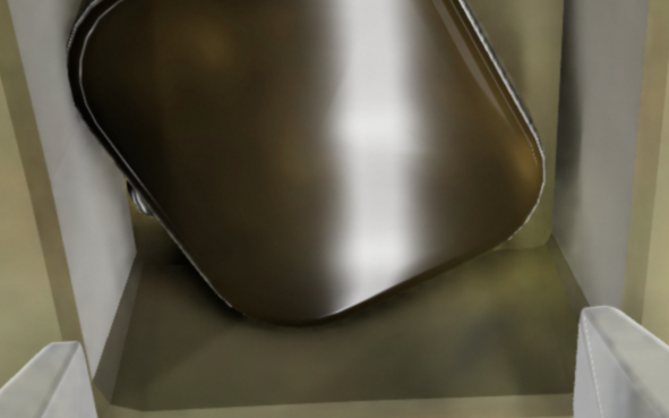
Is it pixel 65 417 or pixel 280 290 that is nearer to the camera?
pixel 65 417

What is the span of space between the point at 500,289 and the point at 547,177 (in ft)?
0.048

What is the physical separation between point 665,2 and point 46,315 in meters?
0.068

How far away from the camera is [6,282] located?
128 millimetres

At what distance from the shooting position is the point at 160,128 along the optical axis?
5.19 inches

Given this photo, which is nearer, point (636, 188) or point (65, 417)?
point (65, 417)

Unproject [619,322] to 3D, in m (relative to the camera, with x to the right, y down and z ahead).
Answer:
(0.024, 0.009, 0.108)

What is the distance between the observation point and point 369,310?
0.502 feet

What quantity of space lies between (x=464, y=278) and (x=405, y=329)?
12 millimetres

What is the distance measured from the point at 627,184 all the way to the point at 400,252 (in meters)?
0.027

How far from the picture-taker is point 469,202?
0.139 m

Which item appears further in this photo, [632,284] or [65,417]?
[632,284]

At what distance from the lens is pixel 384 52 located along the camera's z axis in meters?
0.128

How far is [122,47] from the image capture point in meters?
0.127

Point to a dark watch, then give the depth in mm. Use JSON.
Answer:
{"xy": [366, 153], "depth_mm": 134}

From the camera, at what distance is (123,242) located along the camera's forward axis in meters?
0.152

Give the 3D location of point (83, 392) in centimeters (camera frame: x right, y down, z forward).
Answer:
(-2.2, 1.6, 11.2)

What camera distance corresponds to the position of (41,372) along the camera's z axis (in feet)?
0.342
